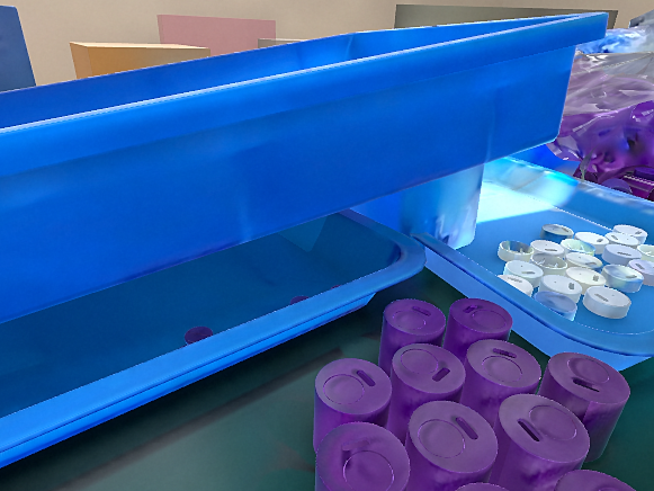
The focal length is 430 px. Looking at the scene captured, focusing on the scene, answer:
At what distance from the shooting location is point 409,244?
0.251 meters

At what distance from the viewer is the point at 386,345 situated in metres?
0.190

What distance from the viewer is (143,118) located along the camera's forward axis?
5.14 inches

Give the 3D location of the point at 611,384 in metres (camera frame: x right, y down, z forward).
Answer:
(0.104, 0.051, 0.155)

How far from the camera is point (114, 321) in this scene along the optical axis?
226 millimetres

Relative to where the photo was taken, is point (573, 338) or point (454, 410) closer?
point (454, 410)

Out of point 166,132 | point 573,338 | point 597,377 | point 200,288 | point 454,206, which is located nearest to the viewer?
point 166,132

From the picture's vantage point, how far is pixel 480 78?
19.2 cm

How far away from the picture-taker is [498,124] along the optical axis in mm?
209

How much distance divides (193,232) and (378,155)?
83 millimetres

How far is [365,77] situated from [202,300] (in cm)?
15.4

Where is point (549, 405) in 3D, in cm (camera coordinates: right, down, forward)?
(7.6, 5.5, 14.5)

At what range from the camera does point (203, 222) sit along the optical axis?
0.163 metres

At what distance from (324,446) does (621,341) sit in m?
0.137

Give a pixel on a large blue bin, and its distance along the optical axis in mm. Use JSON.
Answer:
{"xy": [213, 130], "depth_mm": 150}

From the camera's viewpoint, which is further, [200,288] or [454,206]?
[454,206]

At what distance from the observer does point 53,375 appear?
0.190m

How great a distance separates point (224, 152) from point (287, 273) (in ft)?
0.434
